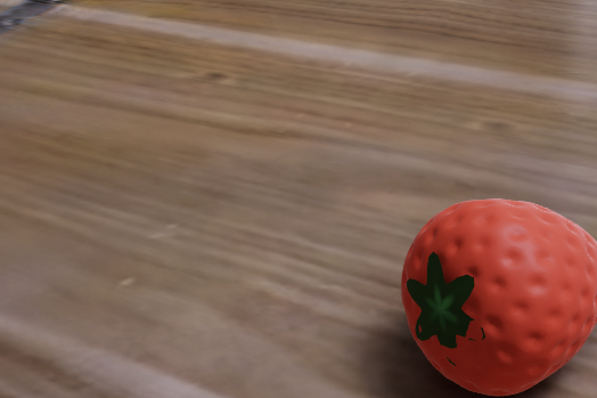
- How much is the width of the red strawberry at (x=477, y=279)?
A) 4.1 cm
B) 2.5 cm
C) 1.5 cm
D) 6.9 cm
- A
